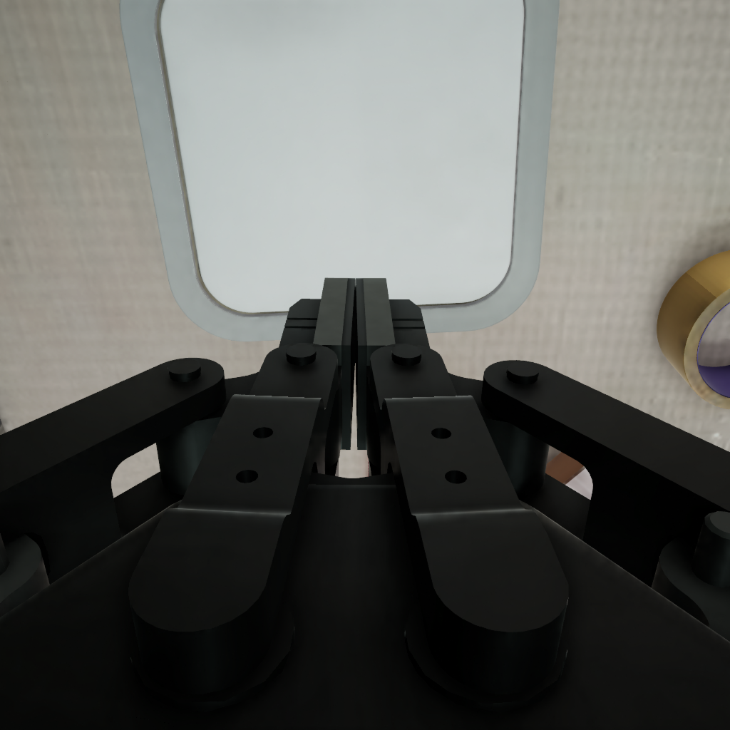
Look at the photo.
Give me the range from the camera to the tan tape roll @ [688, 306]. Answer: about 16.6 in
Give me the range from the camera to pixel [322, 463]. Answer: about 3.9 in
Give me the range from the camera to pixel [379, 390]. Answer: about 4.2 in
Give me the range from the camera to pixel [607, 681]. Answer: about 2.5 in
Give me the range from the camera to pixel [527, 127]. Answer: about 9.5 in
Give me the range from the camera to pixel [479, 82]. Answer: about 9.2 in
